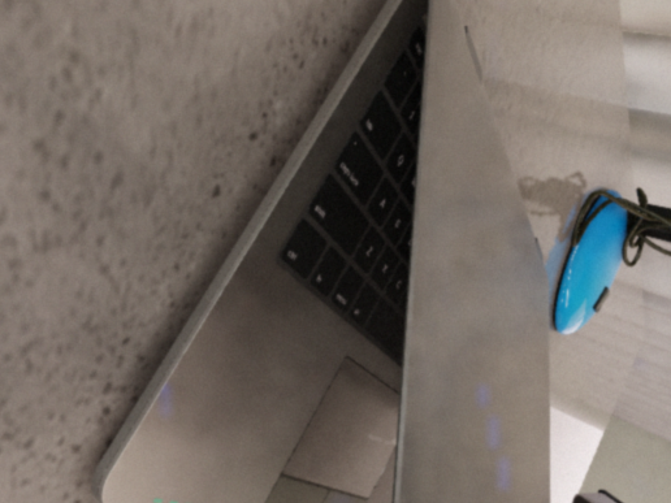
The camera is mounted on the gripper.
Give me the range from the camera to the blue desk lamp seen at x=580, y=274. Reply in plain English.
Approximately 54 cm.
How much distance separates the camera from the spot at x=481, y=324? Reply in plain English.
Roughly 24 cm from the viewpoint.
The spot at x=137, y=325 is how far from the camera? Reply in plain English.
The depth is 19 cm.
